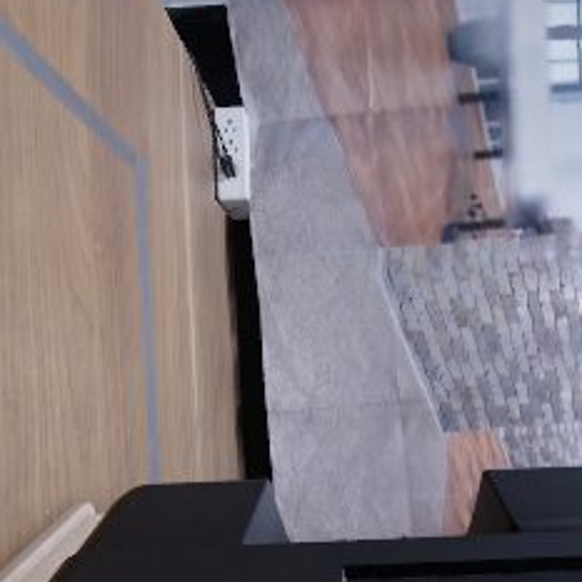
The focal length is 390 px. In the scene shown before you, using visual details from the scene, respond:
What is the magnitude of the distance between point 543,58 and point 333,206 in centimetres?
38.8

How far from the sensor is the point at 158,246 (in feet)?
1.476

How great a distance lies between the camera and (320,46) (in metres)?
0.679

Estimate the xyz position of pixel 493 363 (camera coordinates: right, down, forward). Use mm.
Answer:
(314, 117, 526)

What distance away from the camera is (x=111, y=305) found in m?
0.355

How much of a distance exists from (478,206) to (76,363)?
1.809 ft

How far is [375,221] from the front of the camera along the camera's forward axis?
23.96 inches

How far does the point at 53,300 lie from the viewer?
296 millimetres

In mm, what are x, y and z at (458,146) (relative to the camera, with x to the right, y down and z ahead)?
(272, -203, 613)

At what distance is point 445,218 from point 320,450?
397 mm

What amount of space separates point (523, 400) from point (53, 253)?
1.855 feet

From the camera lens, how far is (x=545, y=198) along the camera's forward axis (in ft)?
1.869

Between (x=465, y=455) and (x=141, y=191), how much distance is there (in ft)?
1.697

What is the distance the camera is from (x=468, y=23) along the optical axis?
25.32 inches

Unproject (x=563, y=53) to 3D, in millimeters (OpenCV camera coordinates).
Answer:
(429, -342, 607)

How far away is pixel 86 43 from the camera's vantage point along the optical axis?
39.0 centimetres

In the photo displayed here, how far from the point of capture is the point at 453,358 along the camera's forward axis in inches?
21.24

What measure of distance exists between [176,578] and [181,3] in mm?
1972
